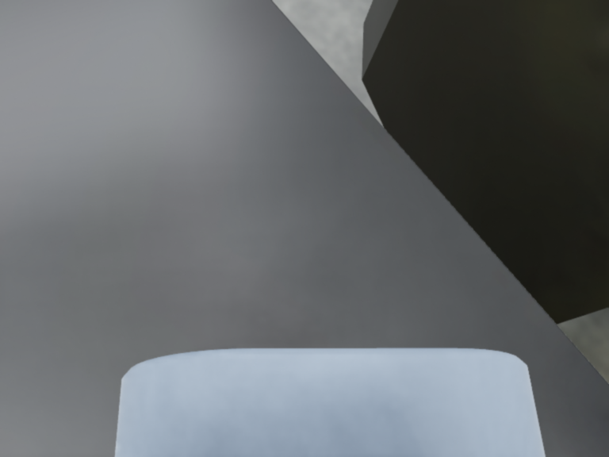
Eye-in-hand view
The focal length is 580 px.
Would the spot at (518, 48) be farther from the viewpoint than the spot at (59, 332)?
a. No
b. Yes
b
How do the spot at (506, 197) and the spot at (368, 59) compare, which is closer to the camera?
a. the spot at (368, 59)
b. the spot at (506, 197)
b
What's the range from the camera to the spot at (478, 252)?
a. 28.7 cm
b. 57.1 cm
a
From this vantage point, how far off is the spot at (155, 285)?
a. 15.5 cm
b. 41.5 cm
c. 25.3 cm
c
